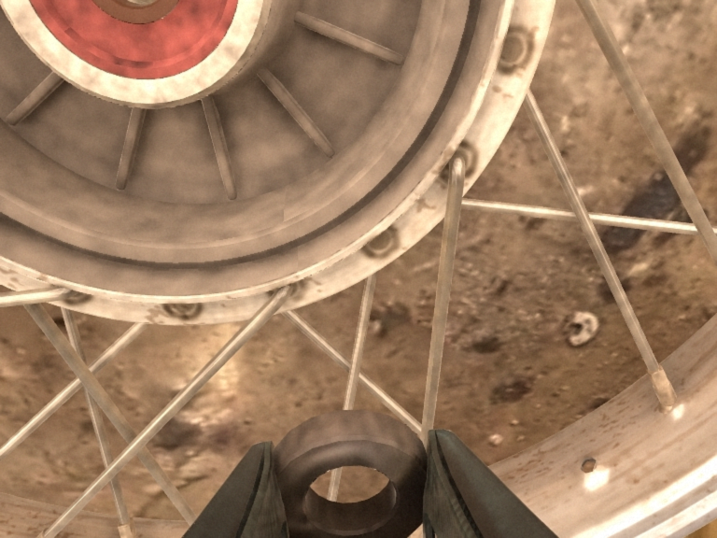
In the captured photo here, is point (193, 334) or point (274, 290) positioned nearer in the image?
point (274, 290)

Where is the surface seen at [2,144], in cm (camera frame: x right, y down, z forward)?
(-8.0, -2.8, 13.4)

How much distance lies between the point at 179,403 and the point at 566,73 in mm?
157

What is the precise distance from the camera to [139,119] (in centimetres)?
14.0

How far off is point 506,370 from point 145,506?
184 mm

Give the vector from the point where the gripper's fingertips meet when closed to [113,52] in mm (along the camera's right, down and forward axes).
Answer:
(-41, -70, 8)

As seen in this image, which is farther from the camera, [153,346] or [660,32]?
[153,346]

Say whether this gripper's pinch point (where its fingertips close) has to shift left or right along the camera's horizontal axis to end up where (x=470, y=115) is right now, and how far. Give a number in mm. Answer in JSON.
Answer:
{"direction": "right", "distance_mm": 23}

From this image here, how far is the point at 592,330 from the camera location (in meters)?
0.252

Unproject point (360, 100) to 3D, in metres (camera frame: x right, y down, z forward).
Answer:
(0.001, -0.041, 0.146)

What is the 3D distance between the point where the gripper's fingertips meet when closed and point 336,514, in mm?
8

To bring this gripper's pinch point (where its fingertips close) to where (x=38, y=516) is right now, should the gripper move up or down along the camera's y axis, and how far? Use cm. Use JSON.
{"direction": "down", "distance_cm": 5.8}

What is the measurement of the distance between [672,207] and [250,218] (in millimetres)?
164

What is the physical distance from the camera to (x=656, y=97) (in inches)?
7.91

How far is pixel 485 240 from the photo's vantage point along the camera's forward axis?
0.223 m

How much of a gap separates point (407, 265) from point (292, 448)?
0.145 meters

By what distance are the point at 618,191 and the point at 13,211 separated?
191mm

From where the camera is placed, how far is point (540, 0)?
113mm

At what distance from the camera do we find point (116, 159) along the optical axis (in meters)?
0.148

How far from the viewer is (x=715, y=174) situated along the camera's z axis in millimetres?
215

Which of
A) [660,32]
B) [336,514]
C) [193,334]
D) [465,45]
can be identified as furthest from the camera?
[193,334]

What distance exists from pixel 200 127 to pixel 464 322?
0.140 meters

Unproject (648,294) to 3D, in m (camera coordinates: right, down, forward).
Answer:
(0.119, 0.010, 0.243)

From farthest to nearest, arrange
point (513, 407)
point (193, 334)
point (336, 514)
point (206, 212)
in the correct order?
point (513, 407) > point (193, 334) > point (206, 212) > point (336, 514)

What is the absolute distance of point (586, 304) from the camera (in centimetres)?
24.4

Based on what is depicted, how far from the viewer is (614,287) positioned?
18.1cm
